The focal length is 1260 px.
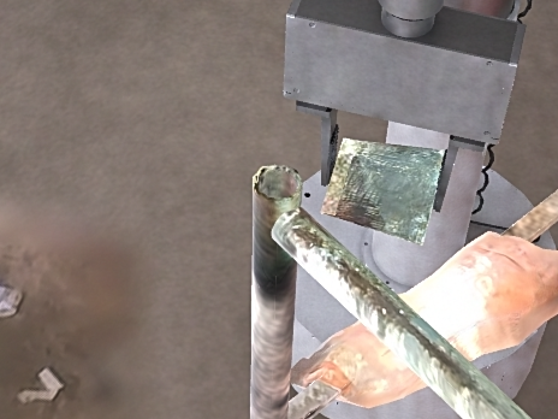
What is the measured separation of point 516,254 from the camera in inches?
62.73

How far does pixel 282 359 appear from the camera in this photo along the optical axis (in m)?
1.298

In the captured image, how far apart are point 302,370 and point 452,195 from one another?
0.562 m

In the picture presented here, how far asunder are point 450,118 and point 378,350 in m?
0.640

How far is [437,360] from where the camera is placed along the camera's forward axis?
3.357 feet

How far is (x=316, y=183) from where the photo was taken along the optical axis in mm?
2312

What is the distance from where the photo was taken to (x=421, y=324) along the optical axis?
1.044m

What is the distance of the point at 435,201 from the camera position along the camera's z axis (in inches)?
39.71

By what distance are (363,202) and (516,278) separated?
1.996 ft

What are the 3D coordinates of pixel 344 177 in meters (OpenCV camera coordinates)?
(0.054, -0.026, 1.031)

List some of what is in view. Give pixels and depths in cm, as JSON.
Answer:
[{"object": "weathered teal-green plate", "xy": [385, 176], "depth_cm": 103.5}, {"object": "orange sack", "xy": [493, 299], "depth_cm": 154.6}]

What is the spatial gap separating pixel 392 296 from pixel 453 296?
0.494 metres

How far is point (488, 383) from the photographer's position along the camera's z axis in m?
1.013

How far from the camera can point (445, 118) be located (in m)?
0.919

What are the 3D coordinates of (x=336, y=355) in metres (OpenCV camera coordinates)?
(0.068, 0.174, 1.492)
